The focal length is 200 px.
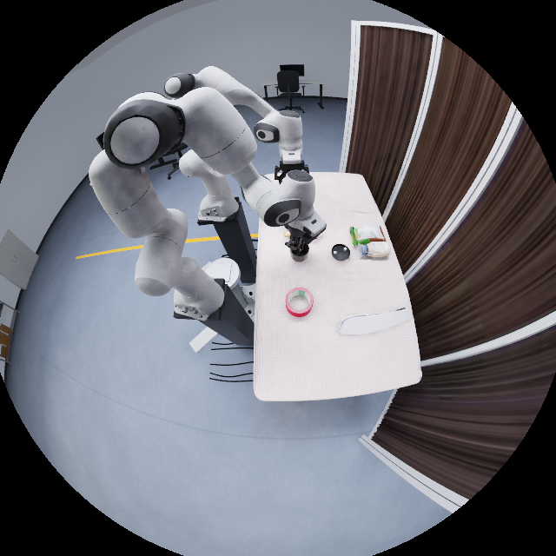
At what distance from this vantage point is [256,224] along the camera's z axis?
75.04 inches

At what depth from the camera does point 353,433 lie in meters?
1.02

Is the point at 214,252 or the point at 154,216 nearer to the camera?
the point at 154,216

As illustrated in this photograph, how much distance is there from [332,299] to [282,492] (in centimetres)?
142.0

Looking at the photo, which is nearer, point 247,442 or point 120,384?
point 247,442

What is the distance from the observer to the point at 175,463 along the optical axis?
0.94 metres

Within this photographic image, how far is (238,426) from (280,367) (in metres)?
0.89

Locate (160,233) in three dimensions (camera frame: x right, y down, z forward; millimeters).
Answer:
(-286, -109, 426)

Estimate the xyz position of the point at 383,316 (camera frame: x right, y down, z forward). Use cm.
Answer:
(38.5, 14.1, 66.1)

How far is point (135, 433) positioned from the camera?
103.0 centimetres

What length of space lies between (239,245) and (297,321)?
64.5 cm

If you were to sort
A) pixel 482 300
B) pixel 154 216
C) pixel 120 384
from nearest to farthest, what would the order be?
pixel 154 216
pixel 482 300
pixel 120 384

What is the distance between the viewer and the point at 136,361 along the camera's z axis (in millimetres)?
1340

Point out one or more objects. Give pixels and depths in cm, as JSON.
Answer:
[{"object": "red tape roll", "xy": [294, 291], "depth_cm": 72.0}, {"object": "white flat panel", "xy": [375, 323], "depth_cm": 66.2}, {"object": "cream bottle", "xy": [377, 246], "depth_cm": 77.6}]

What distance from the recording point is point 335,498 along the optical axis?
767mm

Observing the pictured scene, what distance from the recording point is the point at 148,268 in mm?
387

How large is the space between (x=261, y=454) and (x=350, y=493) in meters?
0.74

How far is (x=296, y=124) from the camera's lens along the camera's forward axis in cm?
53.6
